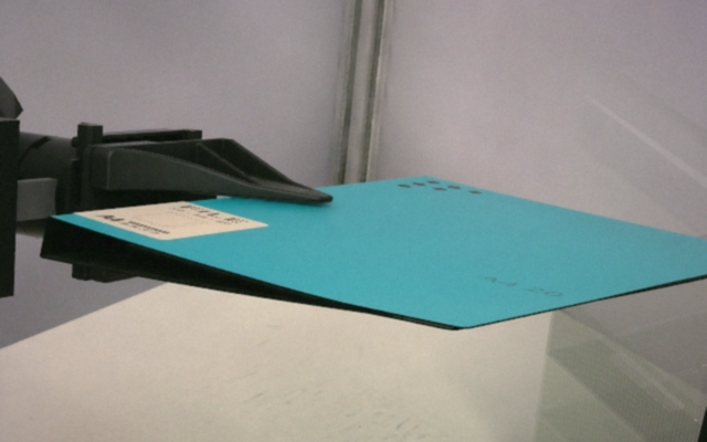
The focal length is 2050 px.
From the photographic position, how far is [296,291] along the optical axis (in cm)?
87.1

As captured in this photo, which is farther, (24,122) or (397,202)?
(24,122)

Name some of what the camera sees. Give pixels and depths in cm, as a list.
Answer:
- blue folder [476, 265]: 95.6 cm

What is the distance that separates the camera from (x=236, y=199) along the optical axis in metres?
1.056

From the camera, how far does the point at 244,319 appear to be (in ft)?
5.435

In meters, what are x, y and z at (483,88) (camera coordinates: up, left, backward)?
(0.113, -0.111, -1.751)

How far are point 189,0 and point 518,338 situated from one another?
38.5 cm

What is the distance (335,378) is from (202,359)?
0.344 ft

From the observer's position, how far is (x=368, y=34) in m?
1.785

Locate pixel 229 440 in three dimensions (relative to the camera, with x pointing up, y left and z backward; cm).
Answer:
(-16.2, 9.2, -151.0)

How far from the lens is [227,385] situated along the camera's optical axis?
1.573 m

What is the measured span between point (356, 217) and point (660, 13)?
0.610 meters

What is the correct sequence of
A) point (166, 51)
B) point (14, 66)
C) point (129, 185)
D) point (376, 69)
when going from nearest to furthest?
point (129, 185)
point (14, 66)
point (166, 51)
point (376, 69)

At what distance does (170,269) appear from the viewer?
3.100 ft

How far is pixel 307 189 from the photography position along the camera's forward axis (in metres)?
1.073

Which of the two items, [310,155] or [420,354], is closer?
[420,354]

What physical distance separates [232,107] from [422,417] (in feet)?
1.161

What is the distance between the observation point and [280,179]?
1085 mm
